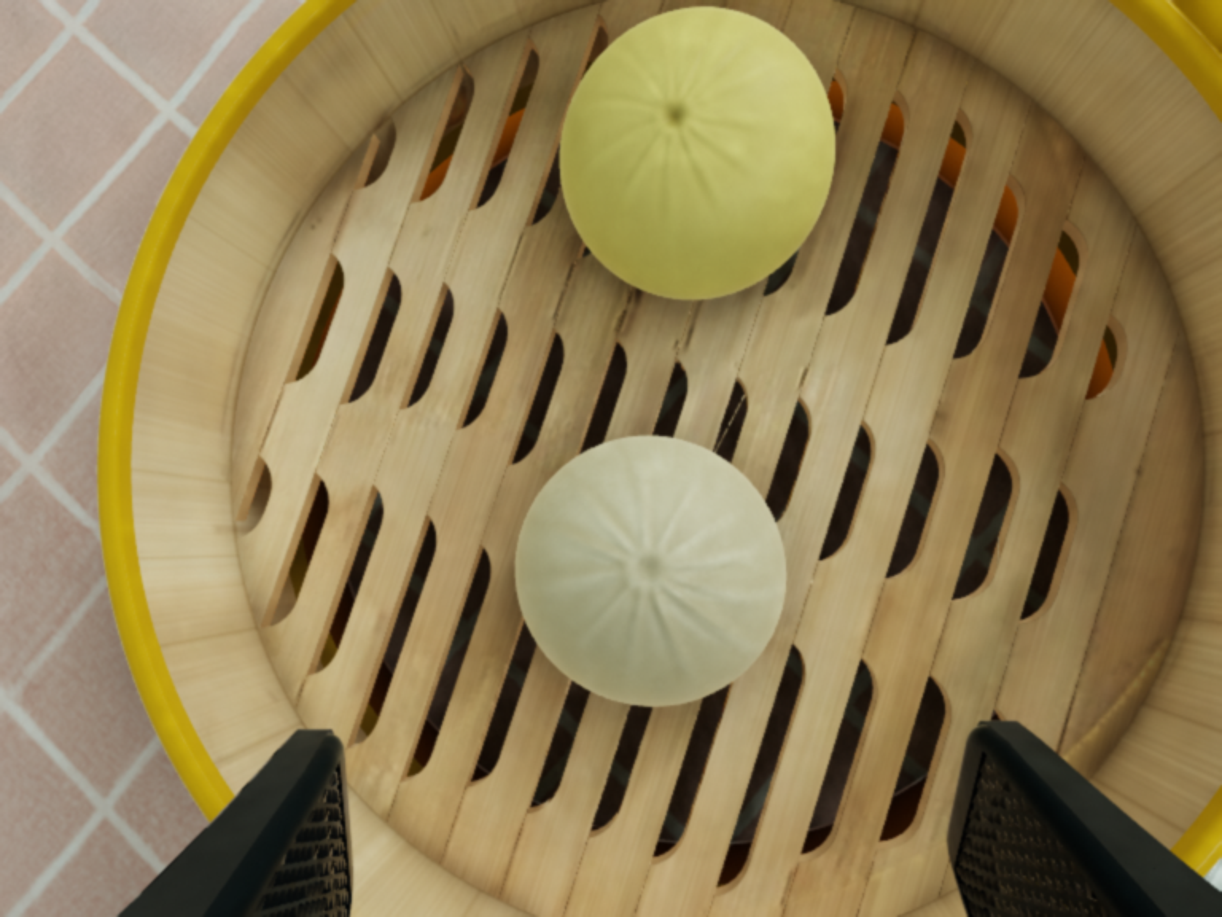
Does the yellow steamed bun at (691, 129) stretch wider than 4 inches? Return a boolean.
False
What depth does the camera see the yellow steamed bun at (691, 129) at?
6.1 inches.
